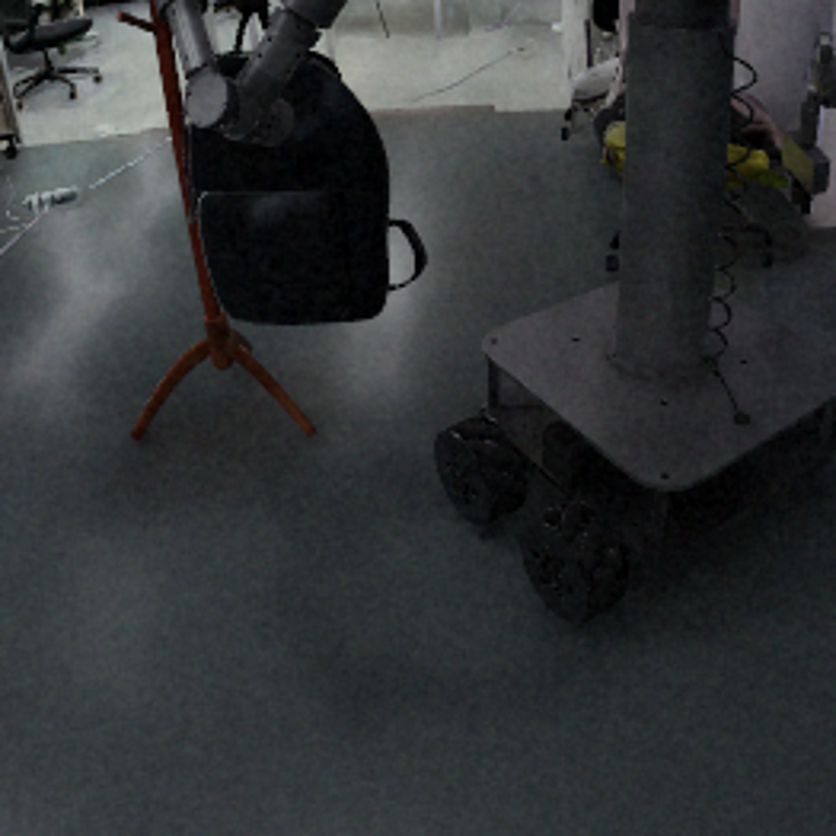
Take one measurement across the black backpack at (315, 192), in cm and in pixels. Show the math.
Physical size ≈ 31.4 cm
Endpoints: (201, 238), (388, 164)
Size in the image = √((388 - 201)² + (238 - 164)²) = 201 px
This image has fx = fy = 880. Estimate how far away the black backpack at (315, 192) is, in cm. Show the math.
Distance from the camera = focal length · physical size / size in the image = 880 · 31.4 / 201 = 137.5 cm
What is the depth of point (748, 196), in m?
2.57
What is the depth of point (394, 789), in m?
1.06
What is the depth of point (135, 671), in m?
1.26
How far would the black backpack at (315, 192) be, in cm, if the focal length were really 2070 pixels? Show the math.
Distance from the camera = focal length · physical size / size in the image = 2070 · 31.4 / 201 = 323.4 cm
